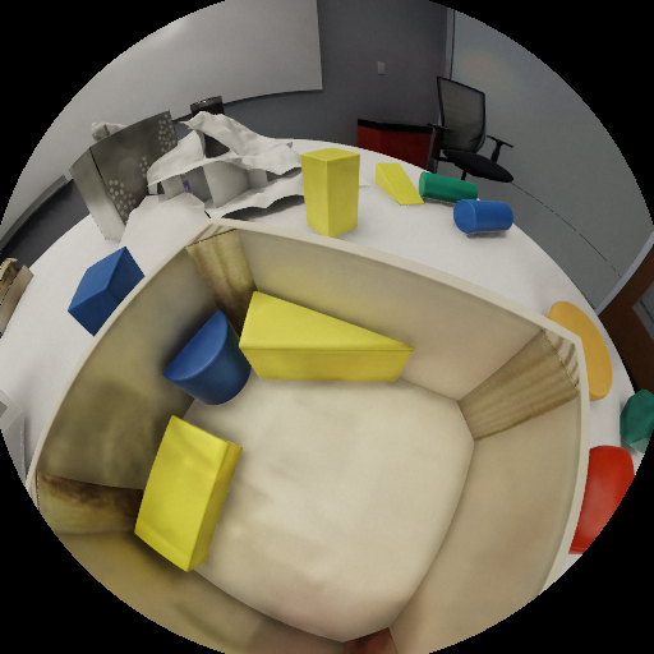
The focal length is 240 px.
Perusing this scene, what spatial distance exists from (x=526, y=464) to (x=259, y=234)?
106 millimetres

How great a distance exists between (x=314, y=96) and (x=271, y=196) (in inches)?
66.02

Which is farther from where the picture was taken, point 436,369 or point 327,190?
point 327,190

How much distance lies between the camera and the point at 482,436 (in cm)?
7.4

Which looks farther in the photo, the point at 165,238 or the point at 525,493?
the point at 165,238

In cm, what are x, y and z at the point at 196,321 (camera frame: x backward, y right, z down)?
(-8.4, -5.2, -0.2)

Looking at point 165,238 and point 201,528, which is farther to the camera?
point 165,238

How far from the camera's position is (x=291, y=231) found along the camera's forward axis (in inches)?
2.54

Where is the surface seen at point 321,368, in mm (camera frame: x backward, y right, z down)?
(-89, -2, 16)

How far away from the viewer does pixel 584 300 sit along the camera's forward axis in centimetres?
12.9

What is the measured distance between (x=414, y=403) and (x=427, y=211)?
18.4 cm

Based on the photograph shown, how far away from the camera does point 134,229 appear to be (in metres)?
0.163

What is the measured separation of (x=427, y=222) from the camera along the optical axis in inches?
7.08

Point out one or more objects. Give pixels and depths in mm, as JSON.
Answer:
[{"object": "yellow triangle block", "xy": [270, 328], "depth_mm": 81}, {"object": "chair", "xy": [452, 114], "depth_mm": 1010}, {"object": "tissue box", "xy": [127, 165], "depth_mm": 142}, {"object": "crumpled white sheet", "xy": [244, 147], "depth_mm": 210}, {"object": "blue block", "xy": [194, 369], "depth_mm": 73}]

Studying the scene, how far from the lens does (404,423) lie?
8.8cm

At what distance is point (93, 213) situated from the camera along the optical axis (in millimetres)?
174

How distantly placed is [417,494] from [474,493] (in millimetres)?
23

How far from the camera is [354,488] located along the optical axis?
0.243 ft
